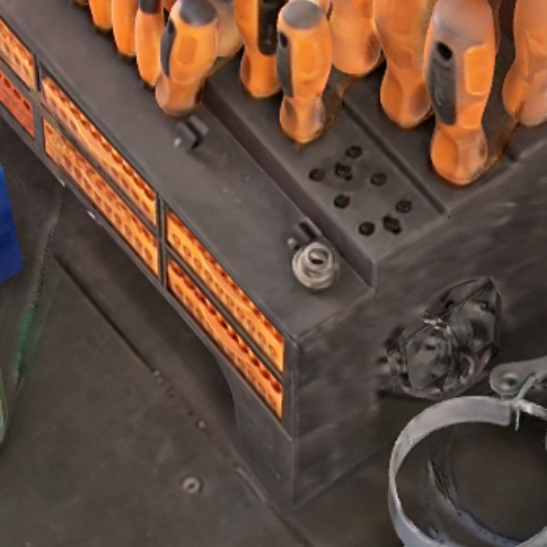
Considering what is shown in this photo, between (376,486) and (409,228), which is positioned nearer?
(409,228)

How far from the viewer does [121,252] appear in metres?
1.674

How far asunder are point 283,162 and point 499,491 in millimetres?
186

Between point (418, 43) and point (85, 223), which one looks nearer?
point (418, 43)

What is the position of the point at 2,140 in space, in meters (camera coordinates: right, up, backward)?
(-0.116, 0.057, -1.703)

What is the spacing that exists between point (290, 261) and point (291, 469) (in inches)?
4.15

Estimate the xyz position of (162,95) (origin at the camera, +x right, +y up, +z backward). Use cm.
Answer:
(-4.3, 6.9, -154.2)

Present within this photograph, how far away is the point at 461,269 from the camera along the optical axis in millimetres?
1549

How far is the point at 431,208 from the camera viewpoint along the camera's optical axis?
150.6 centimetres

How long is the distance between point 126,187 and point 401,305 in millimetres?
121

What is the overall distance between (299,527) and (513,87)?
21.6 cm

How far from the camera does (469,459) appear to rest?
1.624m

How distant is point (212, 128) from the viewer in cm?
155.1

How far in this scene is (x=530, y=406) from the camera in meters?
1.581

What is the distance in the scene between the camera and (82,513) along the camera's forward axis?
5.279 feet

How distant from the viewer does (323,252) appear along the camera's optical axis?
151.1 centimetres

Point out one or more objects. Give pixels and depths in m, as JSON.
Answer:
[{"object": "orange screwdriver", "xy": [308, 62], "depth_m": 1.470}]
